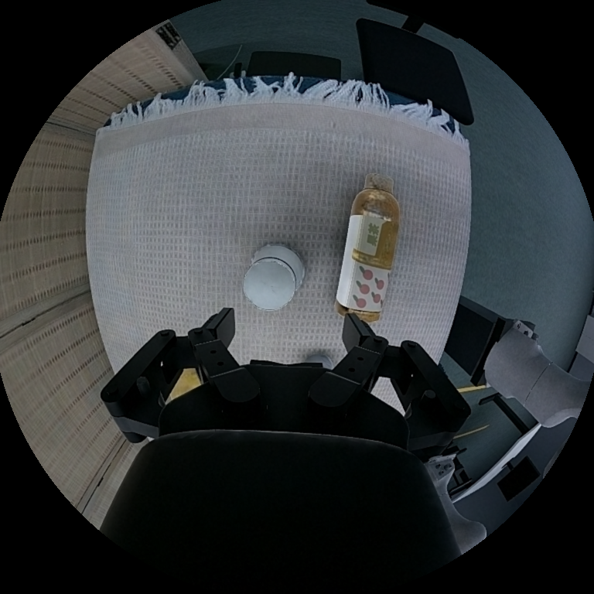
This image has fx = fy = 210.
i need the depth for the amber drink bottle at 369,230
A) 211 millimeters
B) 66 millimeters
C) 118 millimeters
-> A
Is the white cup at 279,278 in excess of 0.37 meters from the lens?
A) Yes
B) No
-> B
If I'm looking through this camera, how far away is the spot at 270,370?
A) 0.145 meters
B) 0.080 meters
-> B
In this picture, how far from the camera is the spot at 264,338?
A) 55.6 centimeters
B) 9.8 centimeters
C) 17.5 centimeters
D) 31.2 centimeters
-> D
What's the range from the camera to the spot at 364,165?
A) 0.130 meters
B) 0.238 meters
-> B
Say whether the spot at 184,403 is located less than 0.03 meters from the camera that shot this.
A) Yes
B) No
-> B
